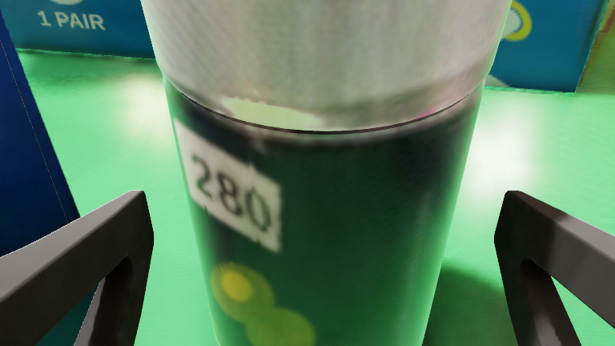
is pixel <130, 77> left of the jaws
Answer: Yes
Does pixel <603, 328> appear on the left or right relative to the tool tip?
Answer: right
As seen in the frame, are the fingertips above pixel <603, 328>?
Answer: Yes
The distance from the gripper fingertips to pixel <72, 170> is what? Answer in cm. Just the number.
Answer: 14.5
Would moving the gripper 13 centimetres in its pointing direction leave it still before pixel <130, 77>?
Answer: Yes
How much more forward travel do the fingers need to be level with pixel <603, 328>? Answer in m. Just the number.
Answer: 0.016
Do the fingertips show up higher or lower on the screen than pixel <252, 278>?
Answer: Higher
